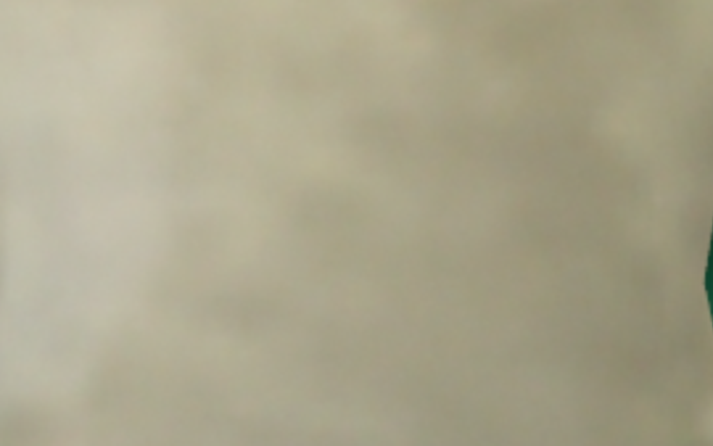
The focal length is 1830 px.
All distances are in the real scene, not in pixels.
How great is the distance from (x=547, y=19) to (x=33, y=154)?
0.070ft

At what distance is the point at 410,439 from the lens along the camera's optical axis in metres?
0.074

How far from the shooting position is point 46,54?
7.3 centimetres

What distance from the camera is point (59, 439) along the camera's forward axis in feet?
0.242

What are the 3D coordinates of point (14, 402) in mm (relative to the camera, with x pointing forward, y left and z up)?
(74, 14, -7)

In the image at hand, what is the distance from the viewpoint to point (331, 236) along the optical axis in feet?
0.241

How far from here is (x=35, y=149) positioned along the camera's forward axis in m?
0.073

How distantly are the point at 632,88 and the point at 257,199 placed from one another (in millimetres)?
16

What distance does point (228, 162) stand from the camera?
2.89 inches

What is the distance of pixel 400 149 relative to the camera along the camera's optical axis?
0.073m

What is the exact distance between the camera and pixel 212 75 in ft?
0.241

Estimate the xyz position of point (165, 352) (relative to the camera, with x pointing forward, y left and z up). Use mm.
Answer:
(74, 8, -5)

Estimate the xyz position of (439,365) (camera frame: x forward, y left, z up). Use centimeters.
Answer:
(7.4, -0.3, -0.6)

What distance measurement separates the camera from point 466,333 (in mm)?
74
